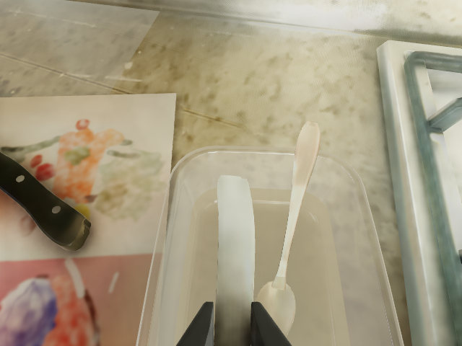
(1) What distance lies between the hob pan grate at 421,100 and the tips of the gripper?
Options: 0.165 m | 0.234 m
Solution: 0.234 m
(2) What distance lies between the steel gas hob at 424,326 and the tips of the gripper?
Options: 0.126 m | 0.246 m
Solution: 0.126 m
(3) What distance lies between the black-handled knife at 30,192 and the tips of the gripper?
Options: 0.241 m | 0.169 m
Solution: 0.169 m
(4) What distance lies between the metal spoon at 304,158 and the tips of the gripper?
Options: 0.037 m | 0.096 m | 0.060 m
Solution: 0.096 m
